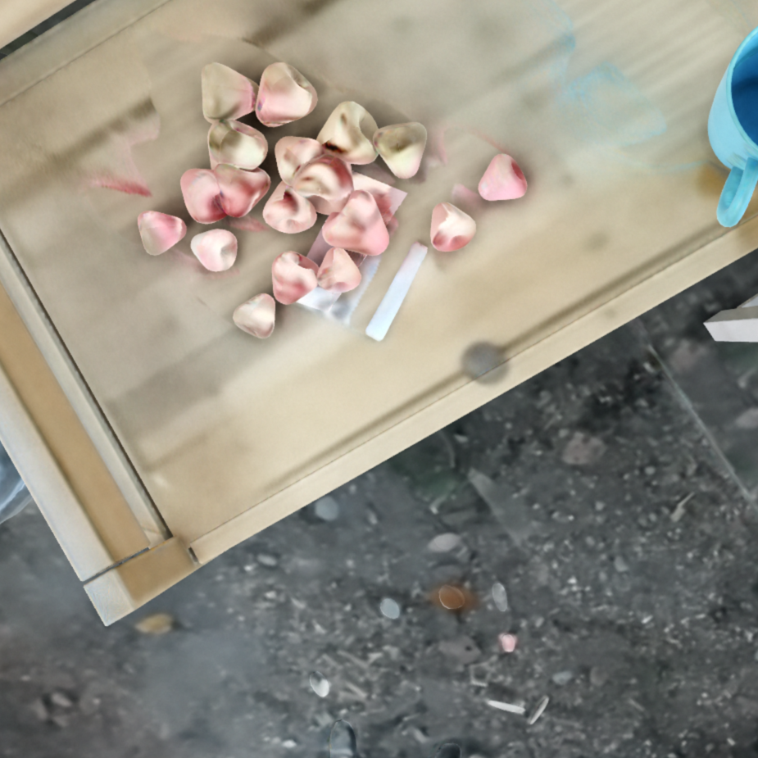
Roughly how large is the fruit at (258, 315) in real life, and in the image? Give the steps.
Real size ≈ 2.8 cm
Endpoints: (233, 314), (274, 316)
Size in pixels = √((274 - 233)² + (316 - 314)²) = 41 px
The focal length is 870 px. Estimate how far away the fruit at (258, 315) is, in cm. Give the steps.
Distance = focal length × real size / size in pixels = 870 × 2.8 / 41 = 59.4 cm
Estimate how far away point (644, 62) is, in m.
0.623
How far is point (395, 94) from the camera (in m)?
0.635
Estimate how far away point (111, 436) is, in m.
0.661
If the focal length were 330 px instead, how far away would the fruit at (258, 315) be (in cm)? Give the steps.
Distance = focal length × real size / size in pixels = 330 × 2.8 / 41 = 22.5 cm
